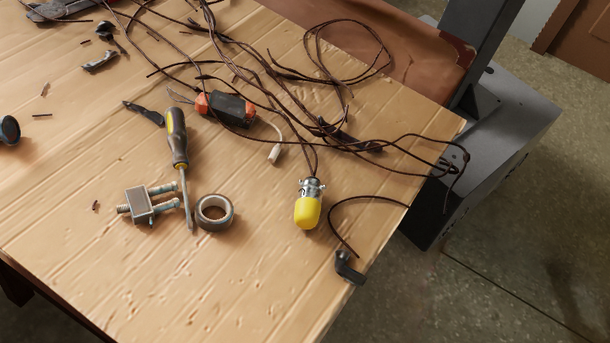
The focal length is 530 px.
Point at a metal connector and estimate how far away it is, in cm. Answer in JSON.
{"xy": [146, 213], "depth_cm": 56.1}
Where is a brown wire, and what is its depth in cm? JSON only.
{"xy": [206, 78], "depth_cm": 66.5}
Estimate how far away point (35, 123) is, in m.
0.628
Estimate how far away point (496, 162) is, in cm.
126.7
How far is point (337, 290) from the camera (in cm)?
56.5
